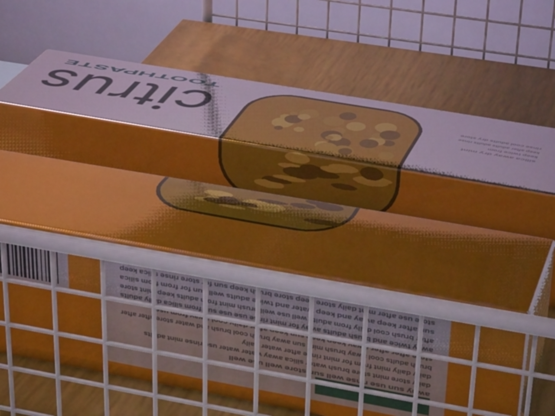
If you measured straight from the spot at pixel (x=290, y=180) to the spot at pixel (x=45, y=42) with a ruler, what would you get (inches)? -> 33.0 inches
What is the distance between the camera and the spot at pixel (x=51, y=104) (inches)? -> 21.3 inches
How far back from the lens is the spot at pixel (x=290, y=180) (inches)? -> 20.4 inches
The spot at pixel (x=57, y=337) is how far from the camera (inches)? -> 16.5 inches
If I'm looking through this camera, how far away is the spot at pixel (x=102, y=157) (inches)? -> 21.2 inches
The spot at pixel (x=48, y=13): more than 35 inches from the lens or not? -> yes
